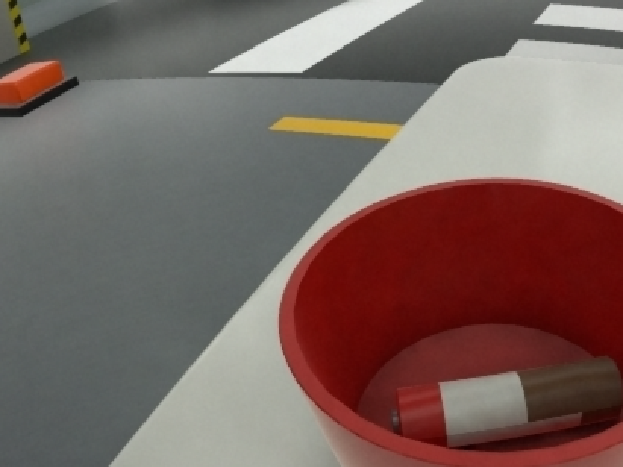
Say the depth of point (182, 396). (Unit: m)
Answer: 0.155
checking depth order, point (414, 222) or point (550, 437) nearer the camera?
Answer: point (550, 437)
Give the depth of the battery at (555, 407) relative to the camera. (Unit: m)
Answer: 0.110
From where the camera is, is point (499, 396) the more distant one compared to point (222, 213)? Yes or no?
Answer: no
